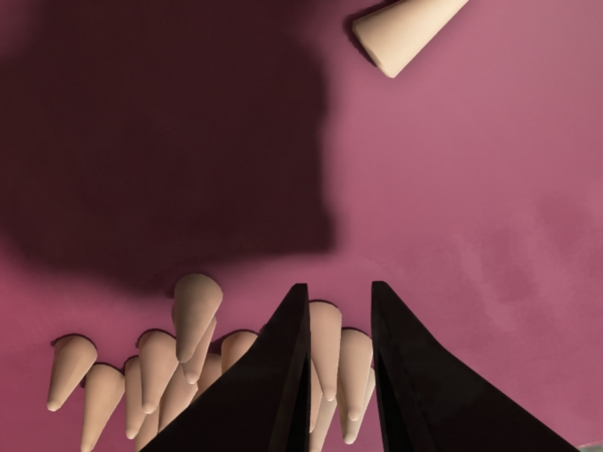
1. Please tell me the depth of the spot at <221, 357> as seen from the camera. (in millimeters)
225 mm.
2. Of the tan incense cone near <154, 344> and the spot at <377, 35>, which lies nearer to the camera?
The spot at <377, 35>.
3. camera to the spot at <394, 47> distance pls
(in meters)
0.136 m.
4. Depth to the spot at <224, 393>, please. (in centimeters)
6.8 cm.
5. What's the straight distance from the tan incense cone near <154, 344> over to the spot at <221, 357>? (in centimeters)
3.0 cm.
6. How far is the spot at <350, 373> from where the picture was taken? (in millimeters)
199 mm.
